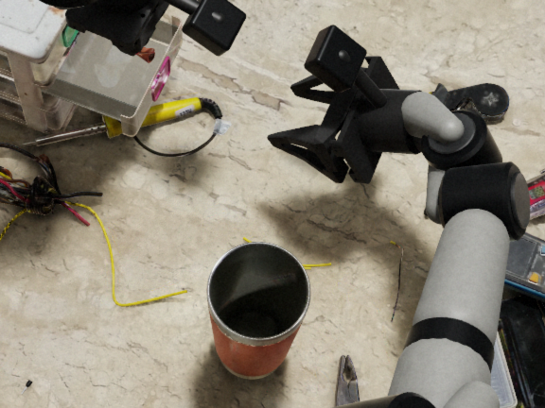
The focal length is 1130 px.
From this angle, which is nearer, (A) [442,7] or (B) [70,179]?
(B) [70,179]

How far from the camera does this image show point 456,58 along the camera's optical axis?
1240 millimetres

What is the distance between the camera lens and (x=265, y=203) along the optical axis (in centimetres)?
115.3

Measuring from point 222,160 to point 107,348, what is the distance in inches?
9.04

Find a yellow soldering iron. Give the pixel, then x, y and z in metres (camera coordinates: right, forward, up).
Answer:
[189, 105], at (-0.086, 1.178, 0.103)

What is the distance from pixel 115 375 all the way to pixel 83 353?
0.123 ft

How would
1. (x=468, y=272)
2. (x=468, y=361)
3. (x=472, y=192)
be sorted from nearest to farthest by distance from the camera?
(x=468, y=361)
(x=468, y=272)
(x=472, y=192)

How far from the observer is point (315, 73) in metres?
0.953

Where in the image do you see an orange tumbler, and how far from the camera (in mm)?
(246, 312), 1088 mm

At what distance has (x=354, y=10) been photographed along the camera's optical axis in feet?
4.127

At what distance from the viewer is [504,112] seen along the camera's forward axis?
1199 millimetres

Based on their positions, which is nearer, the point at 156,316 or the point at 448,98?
the point at 156,316

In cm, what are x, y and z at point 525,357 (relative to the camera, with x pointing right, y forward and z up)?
(24.5, 108.9, -14.9)

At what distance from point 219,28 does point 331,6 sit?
0.316 meters

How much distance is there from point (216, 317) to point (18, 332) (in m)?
0.247

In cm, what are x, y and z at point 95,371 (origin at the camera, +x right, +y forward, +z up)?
(-16.7, 107.0, -15.8)

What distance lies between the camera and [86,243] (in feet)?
3.686

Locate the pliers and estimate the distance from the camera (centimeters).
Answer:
(346, 392), 105.6 centimeters

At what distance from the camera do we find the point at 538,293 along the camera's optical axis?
109.2 centimetres

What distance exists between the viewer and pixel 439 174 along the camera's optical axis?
93.5 centimetres
